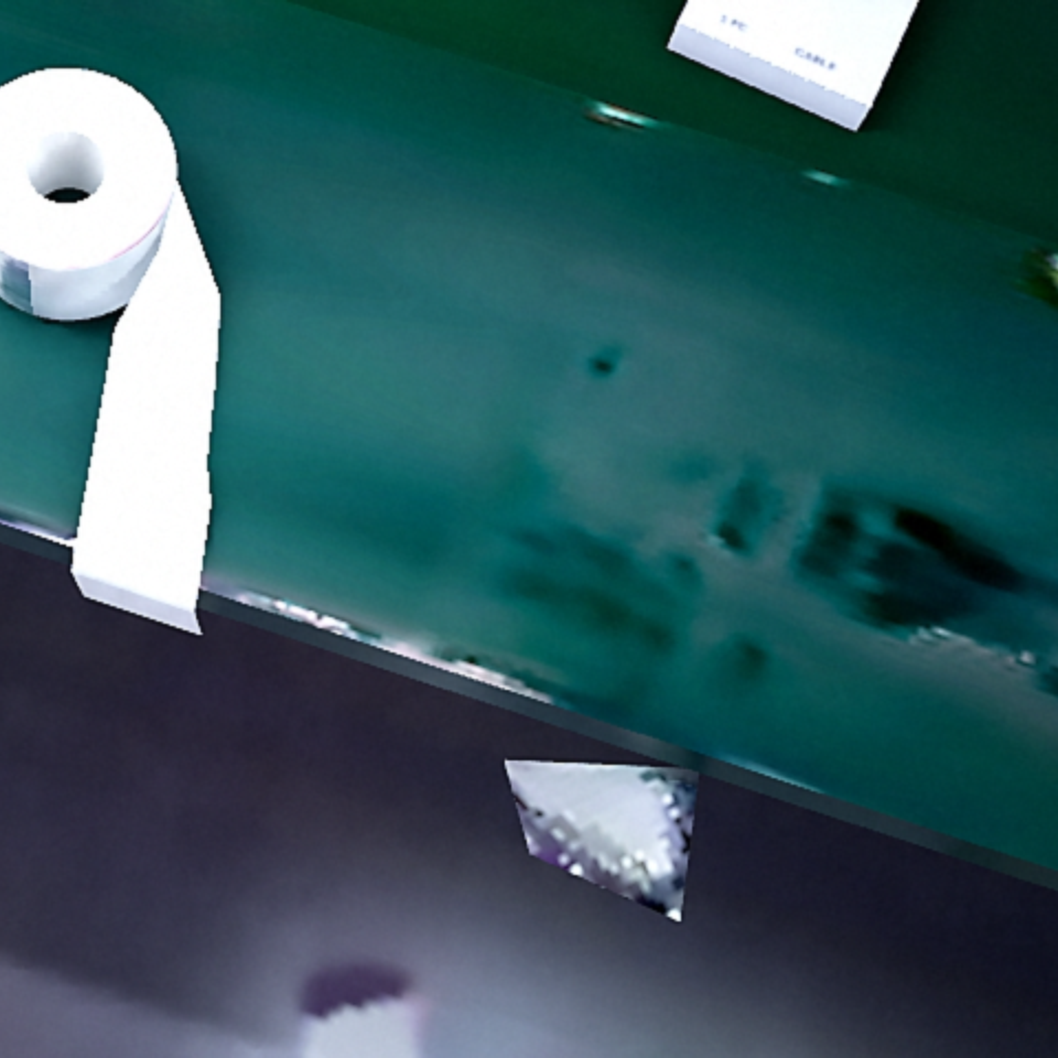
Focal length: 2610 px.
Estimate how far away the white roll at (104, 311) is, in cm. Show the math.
True span ≈ 27.5 cm
Opposite edges: (32, 73), (194, 605)
Span in pixels = √((194 − 32)² + (605 − 73)²) = 556 px
Depth = focal length × true span ÷ span in pixels = 2610 × 27.5 ÷ 556 = 129.1 cm
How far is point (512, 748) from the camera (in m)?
2.015
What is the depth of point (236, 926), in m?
1.966
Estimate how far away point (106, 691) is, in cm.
201.6
